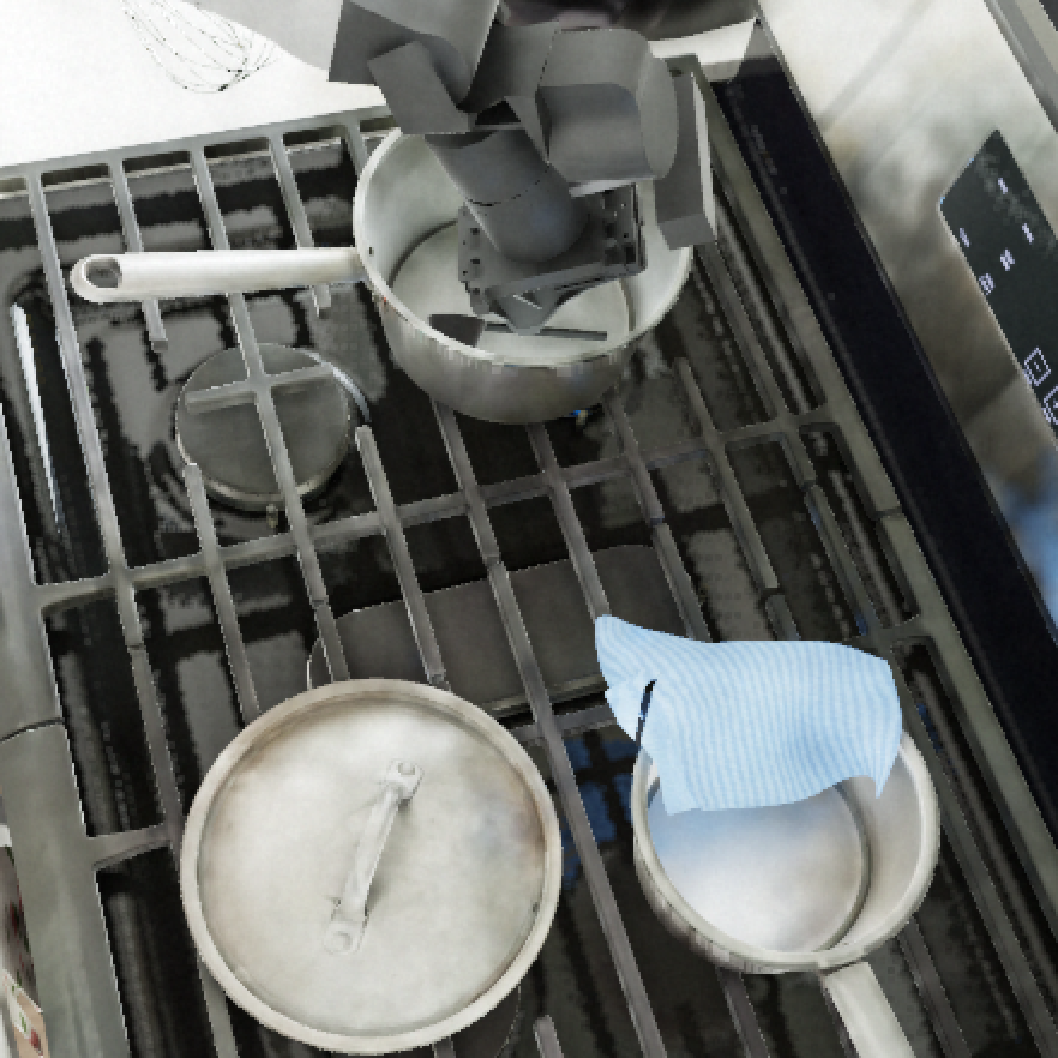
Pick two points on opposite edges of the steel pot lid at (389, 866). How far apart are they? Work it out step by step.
Actual size ≈ 19.3 cm
Edges: (180, 866), (560, 866)
Size in the image = 560 - 180 = 380 px
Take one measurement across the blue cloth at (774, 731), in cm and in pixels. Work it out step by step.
Actual size ≈ 14.6 cm
Edges: (614, 712), (897, 746)
Size in the image = sqrt((897 - 614)^2 + (746 - 712)^2) = 285 px
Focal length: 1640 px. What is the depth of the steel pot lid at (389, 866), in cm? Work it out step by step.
Distance from the camera = focal length * actual size / size in the image = 1640 * 19.3 / 380 = 83.3 cm
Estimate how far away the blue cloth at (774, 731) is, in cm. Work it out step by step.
Distance from the camera = focal length * actual size / size in the image = 1640 * 14.6 / 285 = 84.0 cm
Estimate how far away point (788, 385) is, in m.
1.073
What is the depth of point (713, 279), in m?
1.060
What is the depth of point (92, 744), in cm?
89.7
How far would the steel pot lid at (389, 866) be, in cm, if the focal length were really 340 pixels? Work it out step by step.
Distance from the camera = focal length * actual size / size in the image = 340 * 19.3 / 380 = 17.3 cm
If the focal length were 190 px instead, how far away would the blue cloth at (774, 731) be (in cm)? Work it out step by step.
Distance from the camera = focal length * actual size / size in the image = 190 * 14.6 / 285 = 9.7 cm
